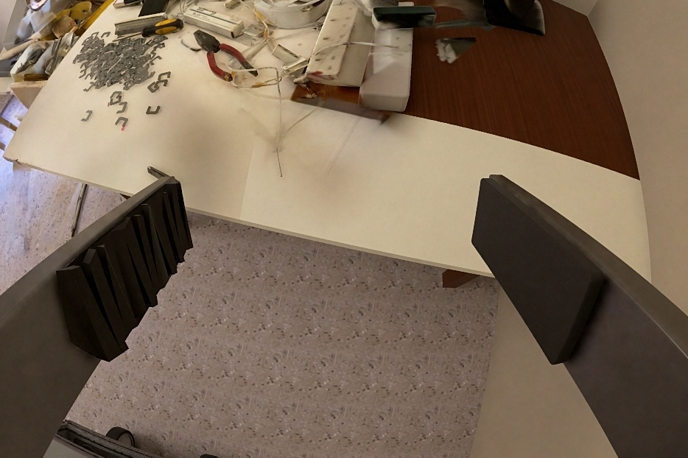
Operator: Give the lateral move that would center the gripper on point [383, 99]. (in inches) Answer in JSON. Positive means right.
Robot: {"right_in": 2.7}
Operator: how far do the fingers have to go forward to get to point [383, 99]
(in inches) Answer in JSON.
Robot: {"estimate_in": 17.3}
